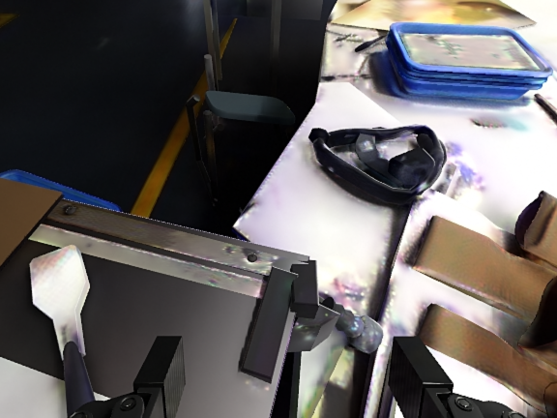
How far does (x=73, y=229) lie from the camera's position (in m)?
0.29

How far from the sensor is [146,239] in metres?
0.29

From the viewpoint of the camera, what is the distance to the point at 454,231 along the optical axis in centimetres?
39.3

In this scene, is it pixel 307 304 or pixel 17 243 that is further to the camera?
pixel 17 243

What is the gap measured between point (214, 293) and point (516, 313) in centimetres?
32.0

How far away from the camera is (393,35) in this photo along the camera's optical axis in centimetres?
71.4

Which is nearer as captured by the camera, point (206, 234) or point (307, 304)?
point (307, 304)

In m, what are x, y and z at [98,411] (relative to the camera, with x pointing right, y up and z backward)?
(-0.044, -0.049, -0.076)

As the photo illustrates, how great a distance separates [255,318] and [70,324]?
134mm

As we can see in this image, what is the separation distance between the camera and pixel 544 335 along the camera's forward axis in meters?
0.34

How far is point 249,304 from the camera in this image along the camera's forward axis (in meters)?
0.26

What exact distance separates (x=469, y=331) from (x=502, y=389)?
0.163ft

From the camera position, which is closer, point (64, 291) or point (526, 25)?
point (64, 291)

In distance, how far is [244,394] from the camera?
216mm

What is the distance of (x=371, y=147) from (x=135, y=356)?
1.368 ft

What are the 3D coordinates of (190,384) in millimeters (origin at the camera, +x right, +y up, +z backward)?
(-60, -119, -217)

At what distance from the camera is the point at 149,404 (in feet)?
0.25
